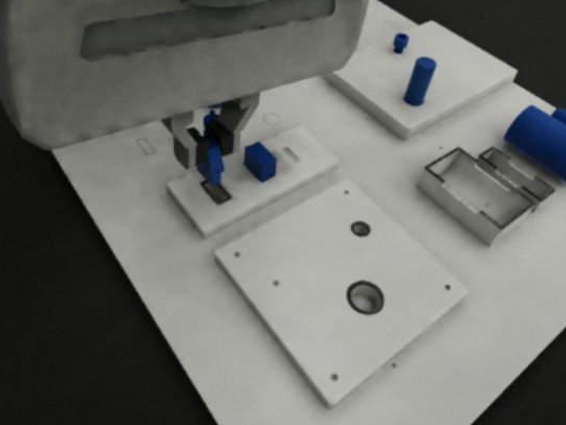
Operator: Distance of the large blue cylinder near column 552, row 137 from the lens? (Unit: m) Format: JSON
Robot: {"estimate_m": 0.338}
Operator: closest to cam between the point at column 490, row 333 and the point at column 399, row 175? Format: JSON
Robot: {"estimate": "point at column 490, row 333"}
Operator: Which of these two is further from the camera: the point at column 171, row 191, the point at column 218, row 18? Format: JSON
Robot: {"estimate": "point at column 171, row 191"}
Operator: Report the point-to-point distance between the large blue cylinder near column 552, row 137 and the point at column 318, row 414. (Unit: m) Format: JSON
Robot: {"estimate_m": 0.262}
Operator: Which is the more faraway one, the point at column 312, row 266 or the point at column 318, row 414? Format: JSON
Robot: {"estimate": "point at column 312, row 266"}
